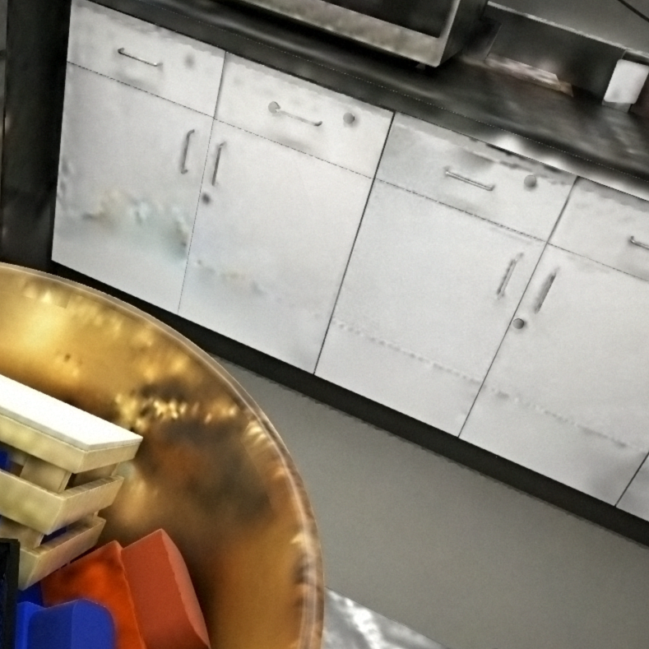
What's the camera's distance to pixel (191, 533) (inches)? -> 15.5
What distance is pixel (340, 510) from the camera at (inches)? -> 74.5
Compare the depth of pixel (325, 588) and pixel (37, 618); which is closer to the camera? -> pixel (37, 618)
Estimate the camera's range to pixel (228, 527). Measure in inches. -> 14.9
Can you tell how far pixel (163, 453) is from the camera (inches)? -> 16.5
What's the distance to pixel (359, 530) from the camera position (inches)? -> 73.1
